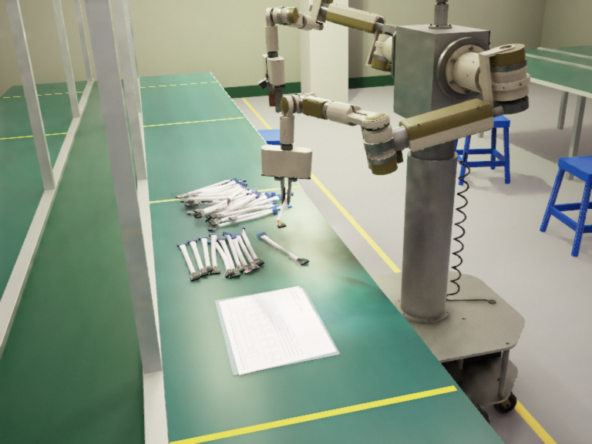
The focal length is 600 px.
1. From the white paper sheets at (294,328), how far is the surface at (181,127)? Round it. Answer in a sentence.
A string stretched from the white paper sheets at (294,328) to the surface at (181,127) would measure 2.0 m.
2. Find the distance between the harness at (227,223) and the camera. Round it. Answer in a sentence.
The z-distance from the camera to the harness at (227,223) is 1.9 m.
3. I need the depth offset of the white cable at (257,194) relative to the white paper sheets at (294,328), please. Round it. Answer in a sentence.
From the viewpoint, the white cable at (257,194) is farther than the white paper sheets at (294,328) by approximately 0.7 m.
4. Report the depth value at the surface at (412,191). Round it. Answer in a sentence.
From the lens, the surface at (412,191) is about 1.9 m away.
